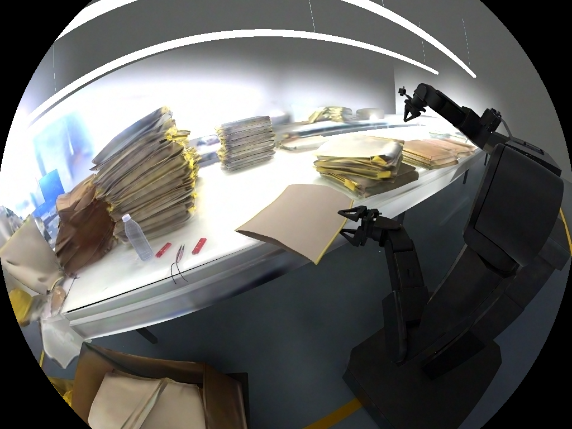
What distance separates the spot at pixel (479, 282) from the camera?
157 mm

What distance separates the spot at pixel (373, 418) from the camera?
455 mm

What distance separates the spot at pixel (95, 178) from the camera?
513 mm

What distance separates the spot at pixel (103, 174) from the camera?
538 mm

